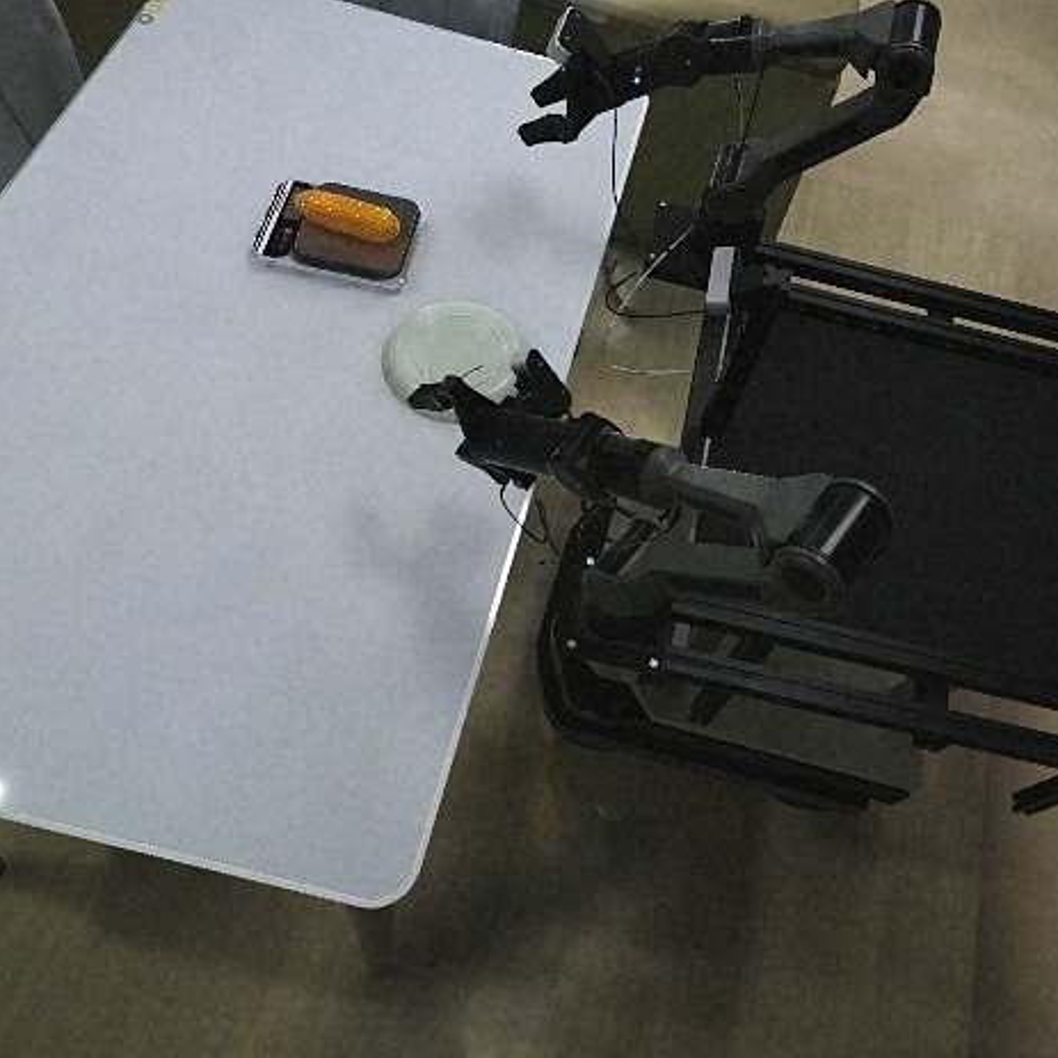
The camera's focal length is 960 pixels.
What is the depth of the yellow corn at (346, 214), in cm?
121.8
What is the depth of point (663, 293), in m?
2.32
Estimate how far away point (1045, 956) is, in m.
1.73
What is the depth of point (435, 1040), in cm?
152.6
